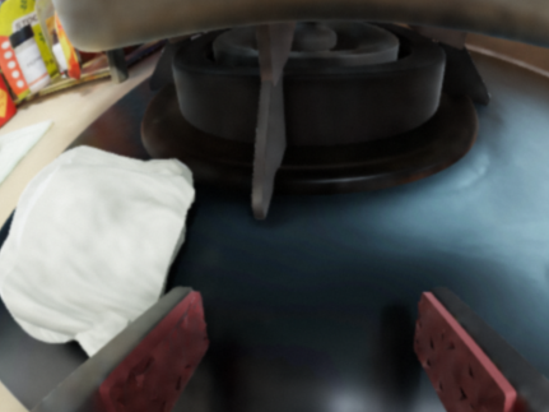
**Question:** Q: in the gripper frame, how should the end effector translate to align with the crumpled cloth @ column 125, row 223, in millimeters?
**Answer:** I'd say 54 mm left and 24 mm up.

**Question:** What's the distance to the crumpled cloth @ column 125, row 223 from the camera position, in millimeters?
**Answer:** I'd say 73 mm.

**Question:** Does the end effector need a leftward or rightward shift to align with pixel column 232, row 263?
**Answer:** Pixel column 232, row 263? left.

**Question:** What's the planar correction from the current tool axis to pixel column 452, row 203, in millimeters?
**Answer:** Roughly 59 mm right and 26 mm up.

